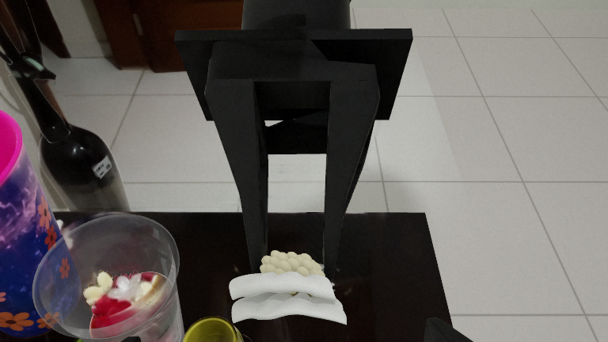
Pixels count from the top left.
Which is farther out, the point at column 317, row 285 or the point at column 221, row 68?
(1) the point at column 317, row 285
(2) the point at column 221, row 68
2
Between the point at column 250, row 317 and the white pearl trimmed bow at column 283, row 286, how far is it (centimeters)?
1.4 cm
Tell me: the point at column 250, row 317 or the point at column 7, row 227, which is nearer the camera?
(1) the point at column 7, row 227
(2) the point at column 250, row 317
2
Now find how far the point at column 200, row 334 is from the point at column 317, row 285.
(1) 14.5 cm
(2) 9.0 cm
1
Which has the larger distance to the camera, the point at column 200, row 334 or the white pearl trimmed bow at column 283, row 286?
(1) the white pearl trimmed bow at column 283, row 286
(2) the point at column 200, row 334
2
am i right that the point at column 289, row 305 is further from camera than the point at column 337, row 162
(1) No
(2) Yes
1
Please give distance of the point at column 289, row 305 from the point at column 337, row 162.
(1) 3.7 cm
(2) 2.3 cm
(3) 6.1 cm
3
